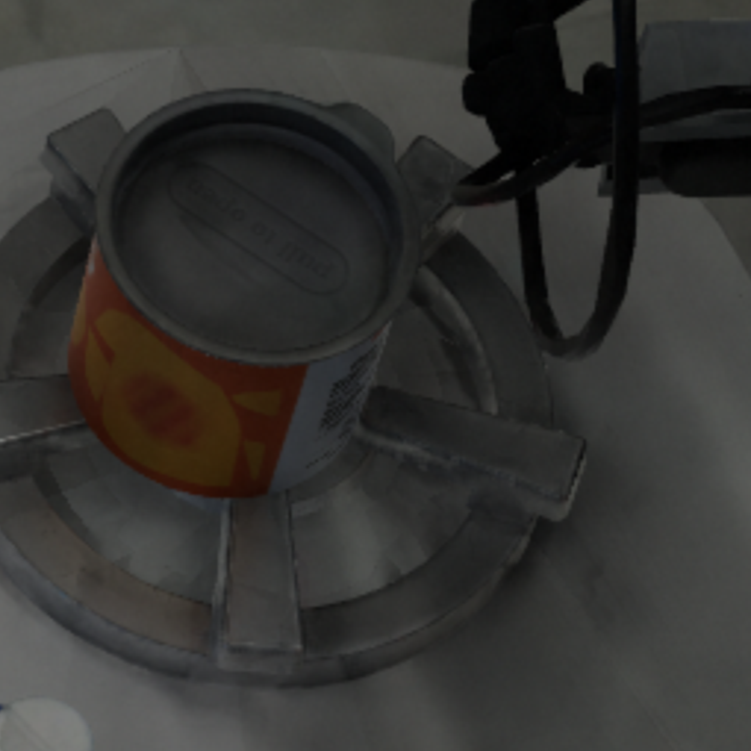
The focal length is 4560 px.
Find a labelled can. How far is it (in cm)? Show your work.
Location: (119, 375)
Opposite edges: (68, 343), (355, 427)
Size in pixels = √((355 − 68)² + (427 − 343)²) = 299 px
Real size ≈ 6.2 cm
Depth = focal length × real size ÷ size in pixels = 4560 × 6.2 ÷ 299 = 94.6 cm
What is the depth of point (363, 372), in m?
0.92
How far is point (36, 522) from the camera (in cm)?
94.9
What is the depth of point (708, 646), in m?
0.97
